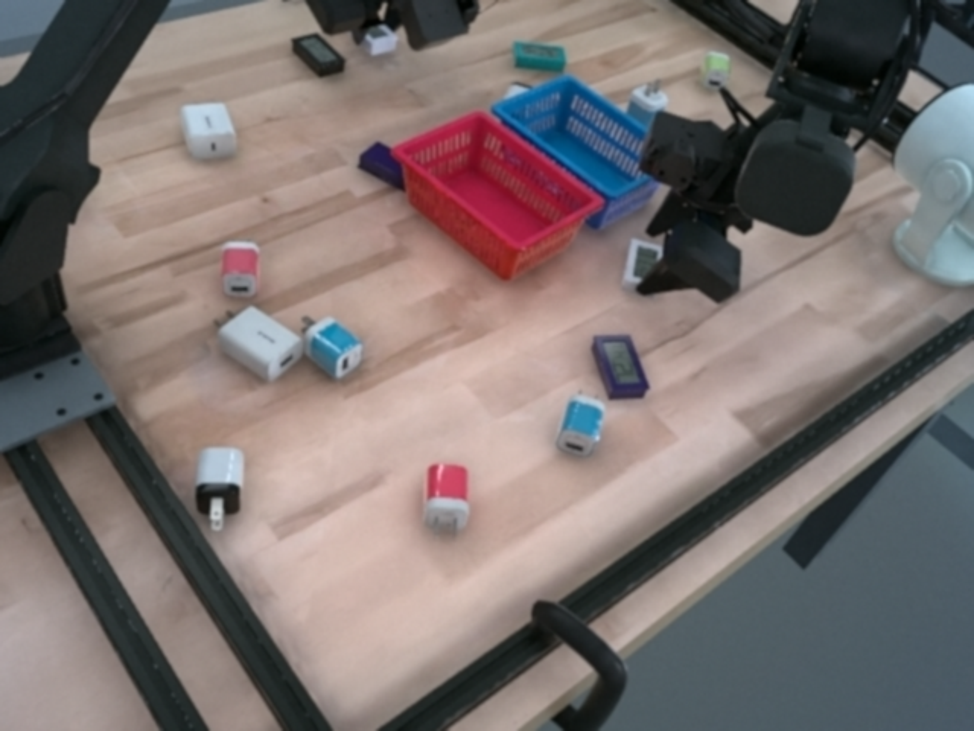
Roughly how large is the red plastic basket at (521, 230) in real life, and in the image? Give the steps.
Actual span ~ 16.1 cm
Edges: (423, 134), (564, 249)
Span in pixels = sqrt((564 - 423)**2 + (249 - 134)**2) = 182 px
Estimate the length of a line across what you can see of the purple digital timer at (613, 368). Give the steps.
Actual span ~ 3.4 cm
Edges: (599, 373), (638, 360)
Span in pixels = sqrt((638 - 599)**2 + (373 - 360)**2) = 41 px
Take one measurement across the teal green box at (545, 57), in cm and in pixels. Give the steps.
Actual span ~ 5.9 cm
Edges: (513, 54), (565, 60)
Span in pixels = sqrt((565 - 513)**2 + (60 - 54)**2) = 52 px
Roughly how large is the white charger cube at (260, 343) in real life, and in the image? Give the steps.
Actual span ~ 5.6 cm
Edges: (228, 322), (291, 364)
Span in pixels = sqrt((291 - 228)**2 + (364 - 322)**2) = 76 px
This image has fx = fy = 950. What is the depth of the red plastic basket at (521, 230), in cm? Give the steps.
Distance from the camera = focal length * actual span / span in pixels = 950 * 16.1 / 182 = 84.0 cm
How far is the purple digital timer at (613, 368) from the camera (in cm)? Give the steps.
Distance from the camera = focal length * actual span / span in pixels = 950 * 3.4 / 41 = 78.8 cm
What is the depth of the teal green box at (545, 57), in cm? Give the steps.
Distance from the camera = focal length * actual span / span in pixels = 950 * 5.9 / 52 = 107.8 cm
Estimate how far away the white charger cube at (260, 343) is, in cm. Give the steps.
Distance from the camera = focal length * actual span / span in pixels = 950 * 5.6 / 76 = 70.0 cm
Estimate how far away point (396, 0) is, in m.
0.894
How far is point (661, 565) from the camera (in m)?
0.633
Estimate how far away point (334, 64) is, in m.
0.964
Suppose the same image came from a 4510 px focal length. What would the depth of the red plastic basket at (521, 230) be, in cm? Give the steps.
Distance from the camera = focal length * actual span / span in pixels = 4510 * 16.1 / 182 = 399.0 cm
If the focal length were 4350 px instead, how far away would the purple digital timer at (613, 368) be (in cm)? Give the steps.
Distance from the camera = focal length * actual span / span in pixels = 4350 * 3.4 / 41 = 360.7 cm
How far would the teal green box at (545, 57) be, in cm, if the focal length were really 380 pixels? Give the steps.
Distance from the camera = focal length * actual span / span in pixels = 380 * 5.9 / 52 = 43.1 cm
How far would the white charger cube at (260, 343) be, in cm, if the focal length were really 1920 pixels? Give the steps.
Distance from the camera = focal length * actual span / span in pixels = 1920 * 5.6 / 76 = 141.5 cm
